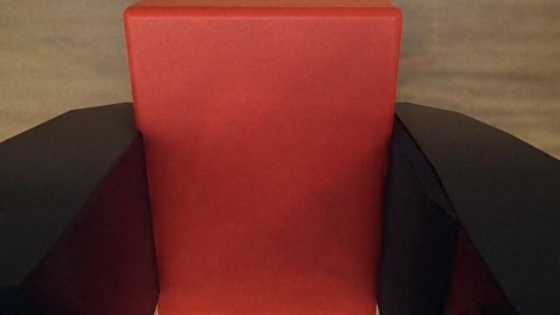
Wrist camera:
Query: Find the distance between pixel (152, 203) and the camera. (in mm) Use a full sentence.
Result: The camera sees pixel (152, 203) at a depth of 65 mm.
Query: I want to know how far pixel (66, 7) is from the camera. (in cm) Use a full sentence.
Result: The camera sees pixel (66, 7) at a depth of 12.6 cm.
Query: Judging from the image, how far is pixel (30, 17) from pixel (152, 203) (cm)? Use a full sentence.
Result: Pixel (30, 17) and pixel (152, 203) sit about 8.6 cm from each other.
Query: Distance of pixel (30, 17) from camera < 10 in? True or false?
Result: True
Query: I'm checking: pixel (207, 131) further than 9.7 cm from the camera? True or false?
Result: False
